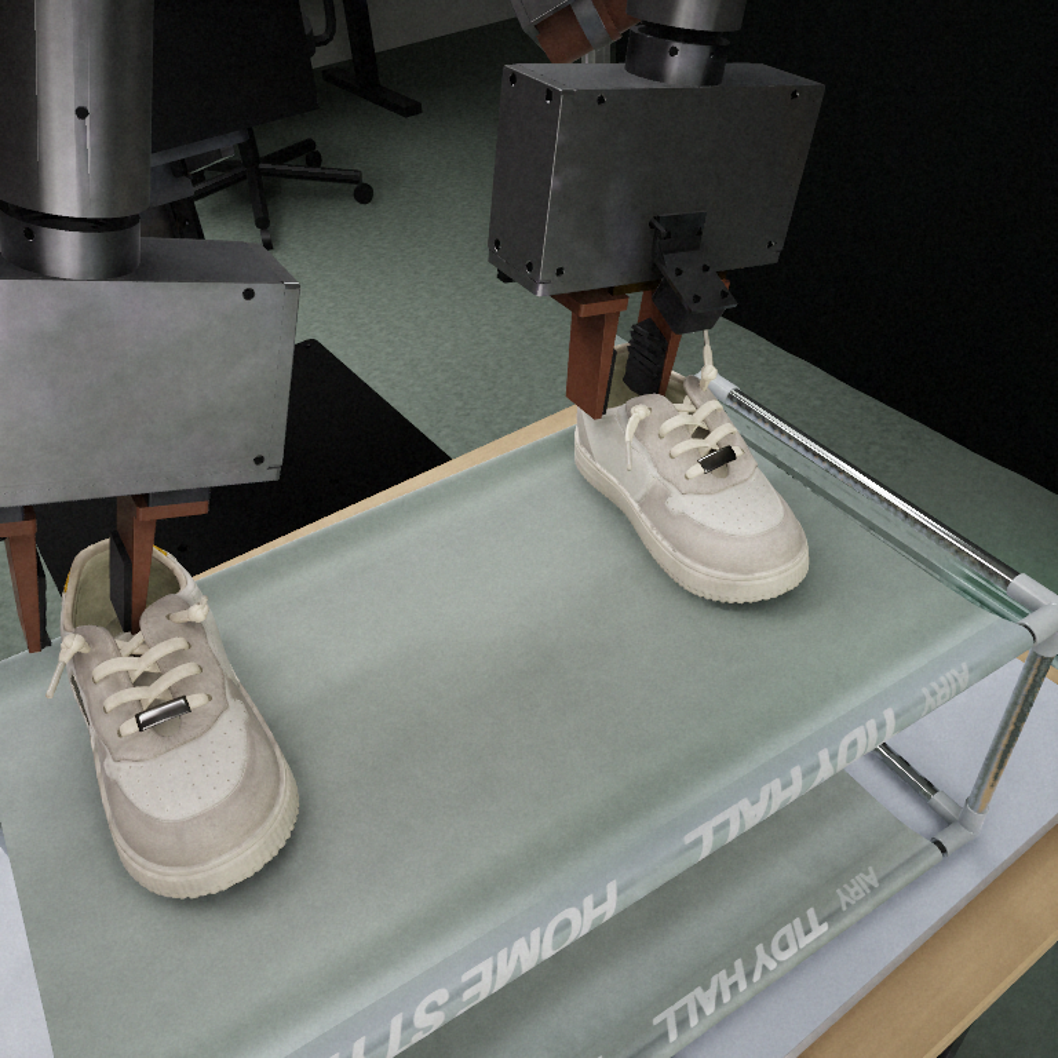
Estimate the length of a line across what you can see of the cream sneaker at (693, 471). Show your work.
Real size ≈ 7.6 cm
Endpoints: (619, 508), (747, 446)
Apparent size = sqrt((747 - 619)^2 + (508 - 446)^2) = 142 px
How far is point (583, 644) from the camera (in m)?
0.459
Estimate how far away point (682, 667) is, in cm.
44.4
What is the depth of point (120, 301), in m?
0.319
